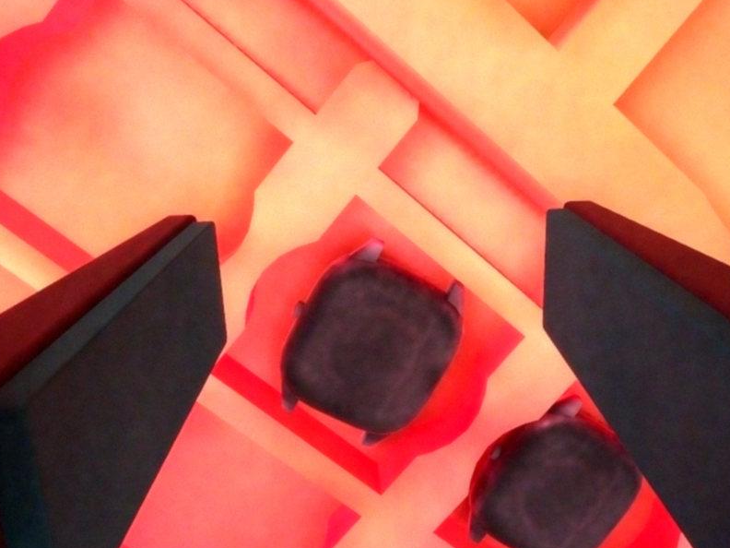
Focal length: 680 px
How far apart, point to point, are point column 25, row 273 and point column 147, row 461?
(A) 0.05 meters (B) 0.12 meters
B
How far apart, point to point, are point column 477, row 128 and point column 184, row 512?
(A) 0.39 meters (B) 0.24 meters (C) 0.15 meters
C
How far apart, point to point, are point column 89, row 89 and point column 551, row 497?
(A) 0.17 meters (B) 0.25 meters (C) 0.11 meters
A
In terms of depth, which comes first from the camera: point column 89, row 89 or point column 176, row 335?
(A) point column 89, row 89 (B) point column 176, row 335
B
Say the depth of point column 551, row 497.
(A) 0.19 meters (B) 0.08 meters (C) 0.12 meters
A
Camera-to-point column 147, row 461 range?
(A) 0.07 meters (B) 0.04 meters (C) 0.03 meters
A
